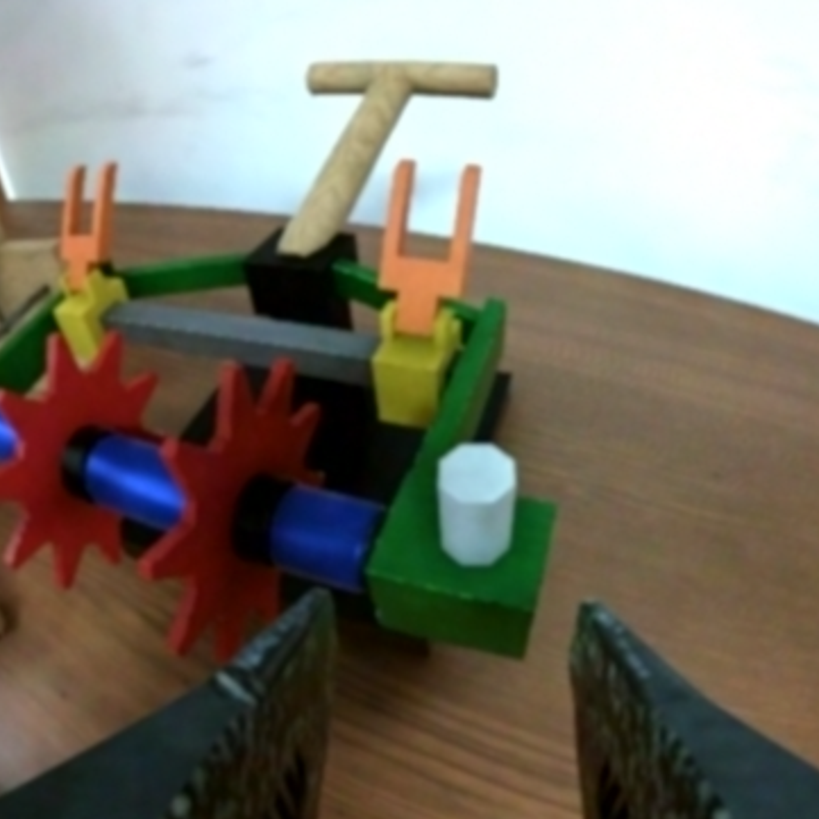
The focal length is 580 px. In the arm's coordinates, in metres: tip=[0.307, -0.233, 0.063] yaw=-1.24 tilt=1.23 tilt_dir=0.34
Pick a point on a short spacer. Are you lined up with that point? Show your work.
Short spacer: pixel (314, 550)
Going straight down, the gripper lands at: (462, 776)
Error right in the picture ≈ -0.033 m
Error up in the picture ≈ 0.027 m
Picture right, in the arm's axes = (cos(yaw), sin(yaw)) = (cos(-1.24), sin(-1.24)) = (0.325, -0.946)
Picture up, in the arm's axes = (-sin(yaw), cos(yaw)) = (0.946, 0.325)
Move = error right × picture right + error up × picture up = -0.033 × (0.325, -0.946) + 0.027 × (0.946, 0.325) = (0.015, 0.040) m
Target = tip + move = (0.307, -0.233) + (0.015, 0.040) = (0.322, -0.193) m
Length of the move = √(0.015² + 0.040²) = 0.043 m
Lined up (within 0.02 m)? 0.043 ≥ 0.02, so no
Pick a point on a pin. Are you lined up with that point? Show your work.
Pin: pixel (482, 507)
Going straight down, the gripper lands at: (462, 776)
Error right in the picture ≈ 0.005 m
Error up in the picture ≈ 0.020 m
Picture right, in the arm's axes = (cos(yaw), sin(yaw)) = (cos(-1.24), sin(-1.24)) = (0.325, -0.946)
Picture up, in the arm's axes = (-sin(yaw), cos(yaw)) = (0.946, 0.325)
Move = error right × picture right + error up × picture up = 0.005 × (0.325, -0.946) + 0.020 × (0.946, 0.325) = (0.021, 0.002) m
Target = tip + move = (0.307, -0.233) + (0.021, 0.002) = (0.328, -0.231) m
Length of the move = √(0.021² + 0.002²) = 0.021 m
Lined up (within 0.02 m)? 0.021 ≥ 0.02, so no
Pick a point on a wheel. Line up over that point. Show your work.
Wheel: pixel (76, 416)
Going straight down, the gripper lands at: (462, 776)
Error right in the picture ≈ -0.116 m
Error up in the picture ≈ 0.061 m
Picture right, in the arm's axes = (cos(yaw), sin(yaw)) = (cos(-1.24), sin(-1.24)) = (0.325, -0.946)
Picture up, in the arm's axes = (-sin(yaw), cos(yaw)) = (0.946, 0.325)
Move = error right × picture right + error up × picture up = -0.116 × (0.325, -0.946) + 0.061 × (0.946, 0.325) = (0.020, 0.130) m
Target = tip + move = (0.307, -0.233) + (0.020, 0.130) = (0.327, -0.103) m
Length of the move = √(0.020² + 0.130²) = 0.132 m
Lined up to begin with (within 0.02 m)? 0.132 ≥ 0.02, so no
